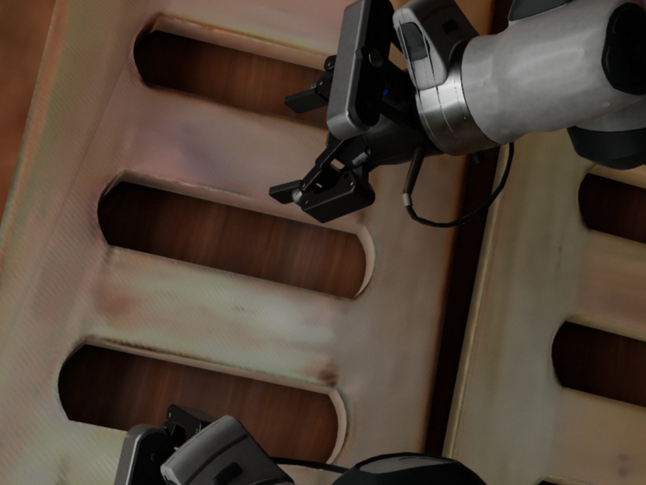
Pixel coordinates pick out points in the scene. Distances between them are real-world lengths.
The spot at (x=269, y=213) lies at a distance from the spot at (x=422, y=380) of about 20cm.
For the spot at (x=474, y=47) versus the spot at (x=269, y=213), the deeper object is the spot at (x=269, y=213).
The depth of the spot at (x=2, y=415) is 117cm.
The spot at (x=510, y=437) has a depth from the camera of 126cm.
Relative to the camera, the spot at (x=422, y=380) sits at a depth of 126cm.
